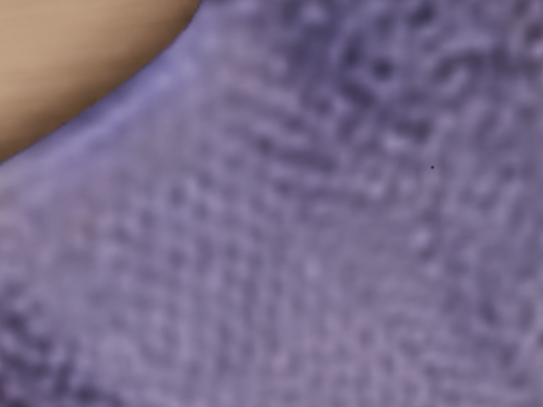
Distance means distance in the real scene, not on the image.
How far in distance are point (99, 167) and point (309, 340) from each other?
0.041 meters

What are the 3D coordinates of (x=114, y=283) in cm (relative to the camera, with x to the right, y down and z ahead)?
(-2.3, 1.2, 20.2)

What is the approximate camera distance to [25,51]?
200 millimetres

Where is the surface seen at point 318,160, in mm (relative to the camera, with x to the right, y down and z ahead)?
(7, -6, 201)

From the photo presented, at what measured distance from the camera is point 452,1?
196 millimetres

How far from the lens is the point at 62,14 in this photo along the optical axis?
199mm

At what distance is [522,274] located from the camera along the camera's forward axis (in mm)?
210

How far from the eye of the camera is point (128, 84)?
0.194 m

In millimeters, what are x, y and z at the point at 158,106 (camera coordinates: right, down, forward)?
(-16, -14, 195)

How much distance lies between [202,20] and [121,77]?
0.69 inches

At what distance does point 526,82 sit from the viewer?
201 mm

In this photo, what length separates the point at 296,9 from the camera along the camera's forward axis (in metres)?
0.194

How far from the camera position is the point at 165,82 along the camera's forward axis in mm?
194

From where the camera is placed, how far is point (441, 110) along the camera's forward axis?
0.659ft
